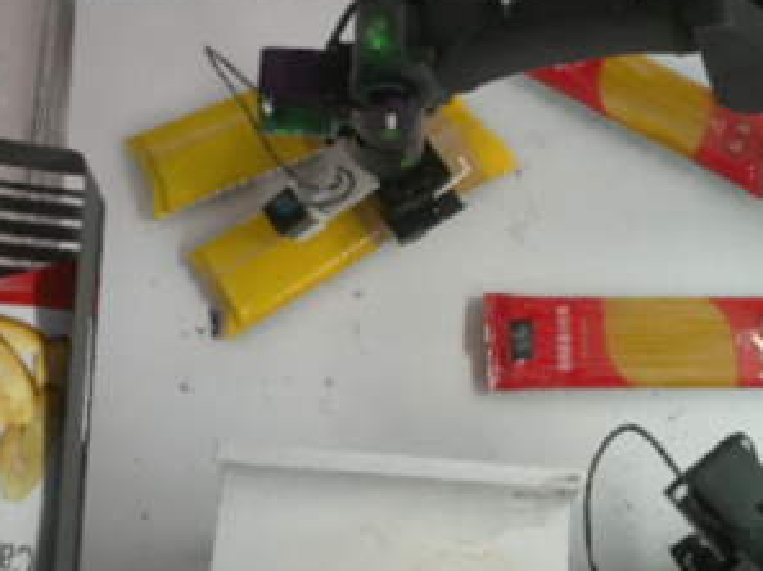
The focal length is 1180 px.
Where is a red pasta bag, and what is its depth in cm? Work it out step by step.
Pixel: (561, 353)
Edges: (652, 296), (652, 388)
Span in the image = 388 - 296 = 92 px
Real span ≈ 8.1 cm
Depth = focal length · real span / span in the image = 1180 · 8.1 / 92 = 103.9 cm
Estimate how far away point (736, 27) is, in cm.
71.4
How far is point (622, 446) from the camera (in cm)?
101.3
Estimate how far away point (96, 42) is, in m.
1.122
